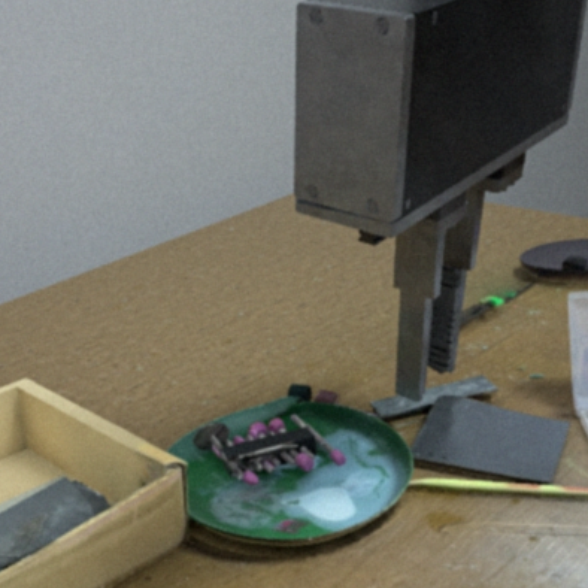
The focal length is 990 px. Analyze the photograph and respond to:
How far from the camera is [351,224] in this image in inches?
14.22

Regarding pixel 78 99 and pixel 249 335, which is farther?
pixel 78 99

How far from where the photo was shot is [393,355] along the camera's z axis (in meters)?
0.630

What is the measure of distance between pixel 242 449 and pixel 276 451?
0.018 m

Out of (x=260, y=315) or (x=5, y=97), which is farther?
(x=5, y=97)

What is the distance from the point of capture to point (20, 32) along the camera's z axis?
804 mm

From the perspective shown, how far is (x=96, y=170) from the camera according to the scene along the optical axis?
0.888 m

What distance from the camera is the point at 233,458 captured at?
0.495 m

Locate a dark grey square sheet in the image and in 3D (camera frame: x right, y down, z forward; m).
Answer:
(496,449), at (0.102, 0.079, 0.509)

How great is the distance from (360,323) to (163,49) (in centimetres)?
37.5

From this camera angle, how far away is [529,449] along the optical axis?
51.0 centimetres

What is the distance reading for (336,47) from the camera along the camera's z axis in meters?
0.337

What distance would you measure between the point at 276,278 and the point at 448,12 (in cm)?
44.1

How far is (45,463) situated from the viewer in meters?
0.520

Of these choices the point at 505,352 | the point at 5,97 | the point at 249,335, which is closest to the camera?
the point at 505,352

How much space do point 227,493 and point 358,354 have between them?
175 millimetres

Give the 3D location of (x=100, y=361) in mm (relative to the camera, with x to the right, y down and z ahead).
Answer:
(-126, 44, 642)

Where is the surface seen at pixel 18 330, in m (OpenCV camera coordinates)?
(-0.197, 0.026, 0.697)
